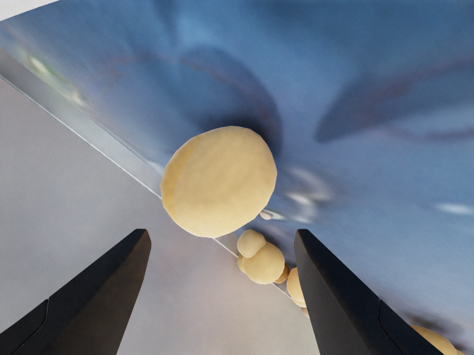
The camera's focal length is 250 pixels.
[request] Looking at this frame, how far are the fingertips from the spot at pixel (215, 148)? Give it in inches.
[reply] 1.3 inches
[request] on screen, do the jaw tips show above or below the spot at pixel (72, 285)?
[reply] above
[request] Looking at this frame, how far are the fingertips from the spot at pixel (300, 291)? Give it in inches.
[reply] 6.4 inches
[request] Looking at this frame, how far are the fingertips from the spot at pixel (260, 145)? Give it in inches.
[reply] 1.5 inches
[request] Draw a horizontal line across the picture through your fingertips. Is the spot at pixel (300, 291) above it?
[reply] no
